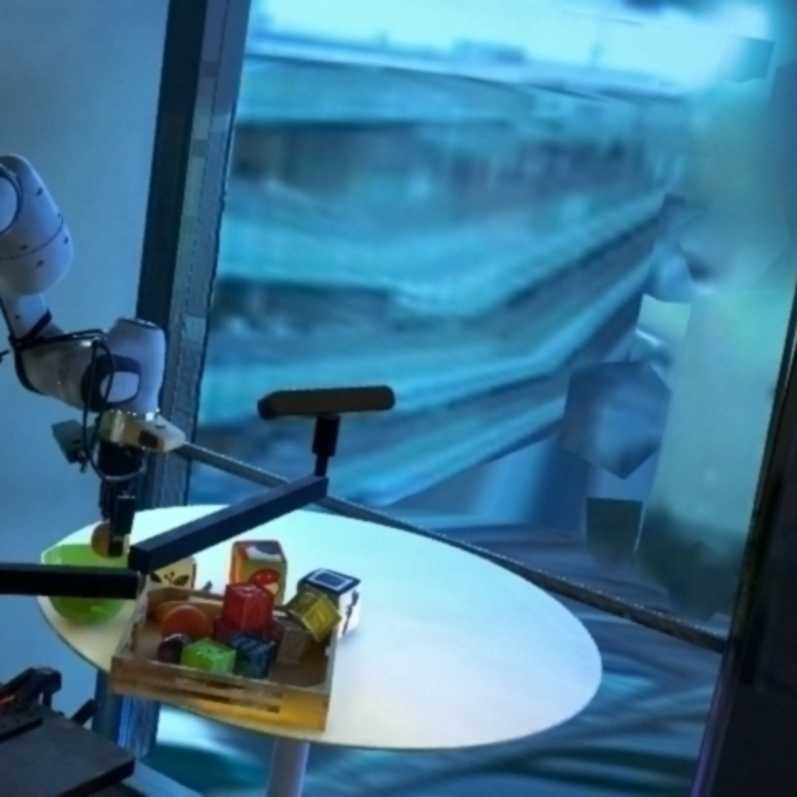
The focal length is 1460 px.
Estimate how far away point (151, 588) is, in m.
2.216
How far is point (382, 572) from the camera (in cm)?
255.4
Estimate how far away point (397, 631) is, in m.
2.312
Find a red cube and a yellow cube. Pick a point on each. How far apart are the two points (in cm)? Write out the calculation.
Red cube: pixel (244, 615), depth ≈ 209.1 cm
Yellow cube: pixel (312, 608), depth ≈ 214.0 cm
Offset across the image ≈ 10.2 cm
Depth offset = 214.0 − 209.1 = 4.9 cm
Total distance = √(offset across the image² + depth offset²) = √(10.2² + 4.9²) = 11.3 cm
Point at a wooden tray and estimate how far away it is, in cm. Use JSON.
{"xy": [271, 698], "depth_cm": 195.7}
